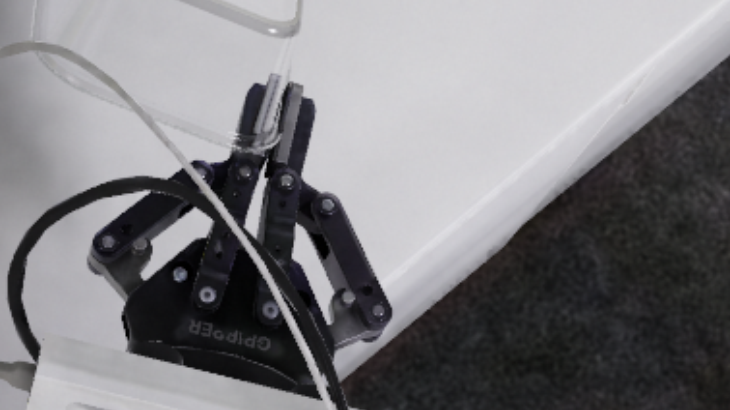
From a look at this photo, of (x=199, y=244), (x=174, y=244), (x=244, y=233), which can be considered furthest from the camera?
(x=174, y=244)

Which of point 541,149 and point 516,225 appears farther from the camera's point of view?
point 516,225

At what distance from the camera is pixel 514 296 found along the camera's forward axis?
8.671 ft

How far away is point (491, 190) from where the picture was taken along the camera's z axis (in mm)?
1741

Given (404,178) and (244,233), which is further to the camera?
(404,178)

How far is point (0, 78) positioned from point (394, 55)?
173mm

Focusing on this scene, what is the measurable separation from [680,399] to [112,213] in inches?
38.31

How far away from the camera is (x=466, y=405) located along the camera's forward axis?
8.636 ft

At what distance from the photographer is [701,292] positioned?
2651mm

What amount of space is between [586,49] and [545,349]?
0.904 m

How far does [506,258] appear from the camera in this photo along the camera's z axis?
264.6 cm

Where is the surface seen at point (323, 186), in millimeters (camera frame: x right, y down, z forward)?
(-18, -8, 1737)

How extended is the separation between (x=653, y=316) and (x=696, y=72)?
0.323 m

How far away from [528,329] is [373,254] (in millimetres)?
914

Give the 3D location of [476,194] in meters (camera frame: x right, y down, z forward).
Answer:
(0.049, -0.005, 1.741)

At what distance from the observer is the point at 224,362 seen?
1.543m

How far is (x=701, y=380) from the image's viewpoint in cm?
264.3

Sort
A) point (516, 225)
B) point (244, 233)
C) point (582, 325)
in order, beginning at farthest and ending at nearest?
1. point (582, 325)
2. point (516, 225)
3. point (244, 233)

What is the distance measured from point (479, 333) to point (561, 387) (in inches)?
2.55

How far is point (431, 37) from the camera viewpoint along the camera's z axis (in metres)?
1.748

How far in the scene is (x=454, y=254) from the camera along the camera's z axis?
206.3cm

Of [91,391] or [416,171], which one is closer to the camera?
[91,391]

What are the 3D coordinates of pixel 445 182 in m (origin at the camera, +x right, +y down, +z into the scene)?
(0.035, -0.010, 1.741)
